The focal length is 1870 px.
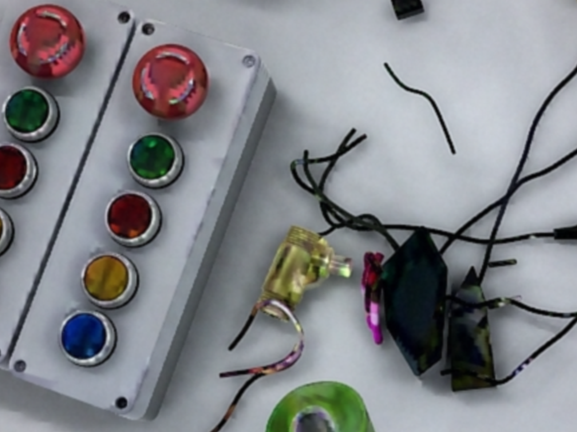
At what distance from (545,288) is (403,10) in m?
0.173

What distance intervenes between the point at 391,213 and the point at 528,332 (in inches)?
3.92

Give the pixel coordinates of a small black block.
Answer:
[410,0]

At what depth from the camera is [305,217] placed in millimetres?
1037

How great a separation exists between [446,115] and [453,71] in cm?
2.5

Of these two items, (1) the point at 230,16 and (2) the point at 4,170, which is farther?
(1) the point at 230,16

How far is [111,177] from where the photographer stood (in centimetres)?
99.0

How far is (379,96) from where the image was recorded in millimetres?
1043

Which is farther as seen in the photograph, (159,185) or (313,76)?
(313,76)

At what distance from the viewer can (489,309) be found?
1.012m

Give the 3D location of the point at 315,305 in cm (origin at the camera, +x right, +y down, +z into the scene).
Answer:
(1.5, 4.9, 102.7)

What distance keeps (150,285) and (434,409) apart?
0.550ft

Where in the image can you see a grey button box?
[107,285]

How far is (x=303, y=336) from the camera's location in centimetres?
100.8

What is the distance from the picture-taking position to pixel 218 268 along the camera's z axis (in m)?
1.039

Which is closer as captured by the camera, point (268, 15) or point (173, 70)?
point (173, 70)

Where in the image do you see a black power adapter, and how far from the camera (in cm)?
[413, 281], 98.8 cm

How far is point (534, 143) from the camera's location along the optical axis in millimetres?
1025

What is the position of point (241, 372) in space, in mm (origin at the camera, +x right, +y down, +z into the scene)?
(-26, 85, 1021)

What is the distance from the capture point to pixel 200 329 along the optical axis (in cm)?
103.4
